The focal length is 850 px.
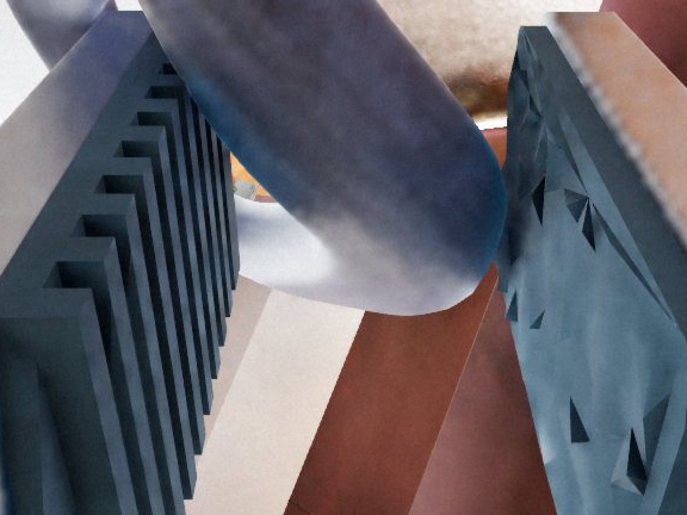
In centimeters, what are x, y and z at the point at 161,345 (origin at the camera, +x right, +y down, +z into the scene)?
(-1.0, 0.5, 4.9)

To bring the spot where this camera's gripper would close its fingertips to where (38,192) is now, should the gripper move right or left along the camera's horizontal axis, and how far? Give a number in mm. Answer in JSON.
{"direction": "left", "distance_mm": 16}

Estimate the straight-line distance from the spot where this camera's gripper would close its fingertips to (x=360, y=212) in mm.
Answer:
23

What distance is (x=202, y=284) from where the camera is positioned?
2.43 inches

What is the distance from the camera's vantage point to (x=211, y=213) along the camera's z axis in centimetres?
6.4

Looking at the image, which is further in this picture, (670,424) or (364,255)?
(364,255)

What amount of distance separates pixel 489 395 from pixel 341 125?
5.582 feet

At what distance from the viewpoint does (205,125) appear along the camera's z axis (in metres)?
0.06

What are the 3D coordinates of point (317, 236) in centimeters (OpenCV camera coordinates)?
(-0.2, -0.1, 6.1)

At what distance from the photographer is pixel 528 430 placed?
1.69m

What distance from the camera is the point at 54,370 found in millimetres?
35

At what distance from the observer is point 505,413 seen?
169.6 centimetres

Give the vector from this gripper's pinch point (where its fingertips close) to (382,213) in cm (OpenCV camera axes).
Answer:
(0.1, 0.7, -2.2)

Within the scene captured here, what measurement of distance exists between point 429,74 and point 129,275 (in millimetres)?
22

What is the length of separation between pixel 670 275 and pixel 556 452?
20 millimetres

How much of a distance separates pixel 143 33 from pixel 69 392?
35mm

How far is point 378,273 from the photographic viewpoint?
2.50 inches

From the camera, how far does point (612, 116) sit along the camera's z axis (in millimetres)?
50

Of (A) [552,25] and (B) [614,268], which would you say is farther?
(A) [552,25]

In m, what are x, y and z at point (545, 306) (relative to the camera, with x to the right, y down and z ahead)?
(0.013, 0.003, 0.056)

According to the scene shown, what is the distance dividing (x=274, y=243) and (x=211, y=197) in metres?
0.04

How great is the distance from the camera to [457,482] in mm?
1671

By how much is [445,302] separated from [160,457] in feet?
0.09
